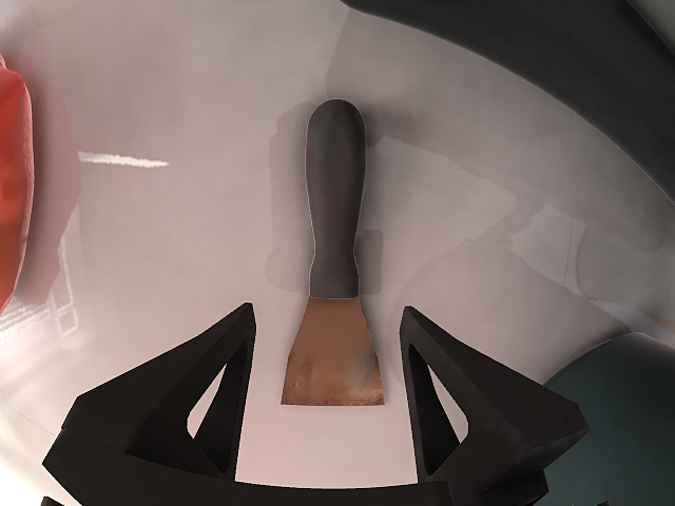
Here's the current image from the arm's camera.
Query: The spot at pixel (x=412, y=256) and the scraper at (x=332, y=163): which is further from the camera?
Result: The spot at pixel (x=412, y=256), it's more distant.
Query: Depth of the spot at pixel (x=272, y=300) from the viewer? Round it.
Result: Around 18 centimeters.
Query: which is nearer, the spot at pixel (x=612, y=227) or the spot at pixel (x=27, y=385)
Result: Pretty sure it's the spot at pixel (x=612, y=227).
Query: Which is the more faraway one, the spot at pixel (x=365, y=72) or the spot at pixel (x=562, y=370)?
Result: The spot at pixel (x=562, y=370), by depth.
